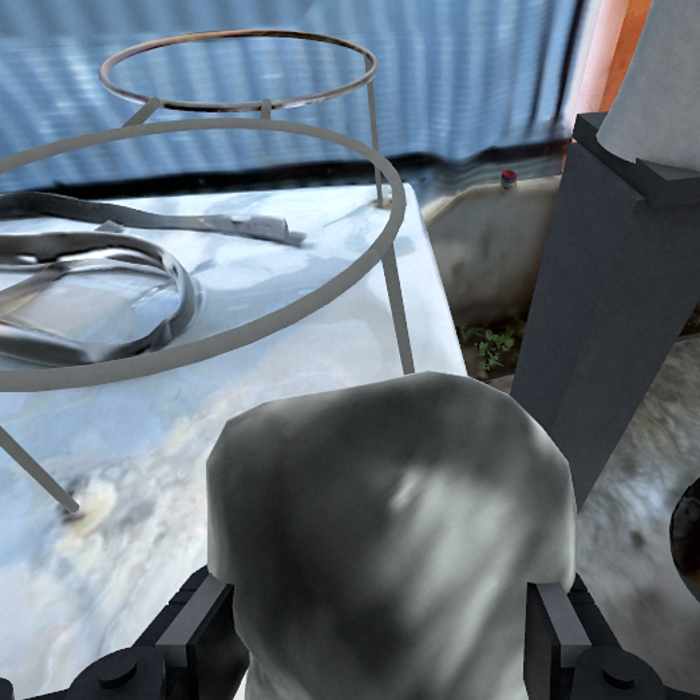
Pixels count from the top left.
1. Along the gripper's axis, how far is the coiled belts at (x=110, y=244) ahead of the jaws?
226mm
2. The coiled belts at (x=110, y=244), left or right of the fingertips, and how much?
207mm to the left
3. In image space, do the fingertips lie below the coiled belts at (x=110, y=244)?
yes
